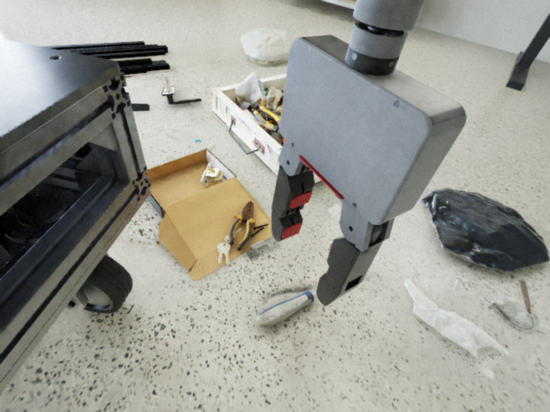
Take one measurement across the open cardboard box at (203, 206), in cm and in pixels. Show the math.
True size ~ 22.8 cm
Edge pixels: (159, 233), (241, 184)
Apparent size = sqrt((241 - 159)**2 + (233 - 184)**2) = 96 px
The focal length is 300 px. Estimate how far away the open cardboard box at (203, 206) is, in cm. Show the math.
Depth = focal length * true size / apparent size = 300 * 22.8 / 96 = 71.2 cm
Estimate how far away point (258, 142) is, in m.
0.86
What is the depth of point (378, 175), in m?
0.26
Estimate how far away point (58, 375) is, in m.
0.46
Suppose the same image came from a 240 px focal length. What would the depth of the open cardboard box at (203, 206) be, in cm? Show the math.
Depth = focal length * true size / apparent size = 240 * 22.8 / 96 = 57.0 cm
